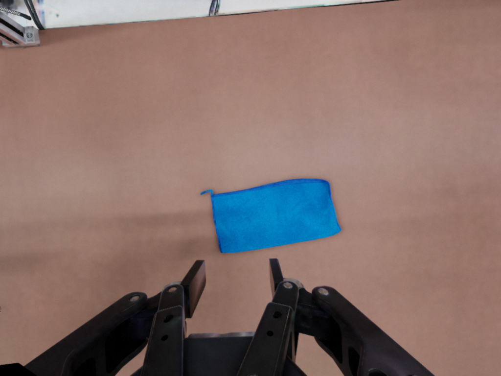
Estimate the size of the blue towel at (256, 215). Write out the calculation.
True size ≈ 29.2 cm
Endpoints: (213, 222), (333, 205)
Size in pixels = sqrt((333 - 213)^2 + (222 - 205)^2) = 121 px
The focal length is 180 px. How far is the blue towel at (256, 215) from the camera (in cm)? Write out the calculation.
Depth = focal length * true size / size in pixels = 180 * 29.2 / 121 = 43.4 cm
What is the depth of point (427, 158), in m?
0.433
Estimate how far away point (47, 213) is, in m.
0.449
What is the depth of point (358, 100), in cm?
43.1
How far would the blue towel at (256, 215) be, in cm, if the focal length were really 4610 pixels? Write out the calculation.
Depth = focal length * true size / size in pixels = 4610 * 29.2 / 121 = 1112.5 cm
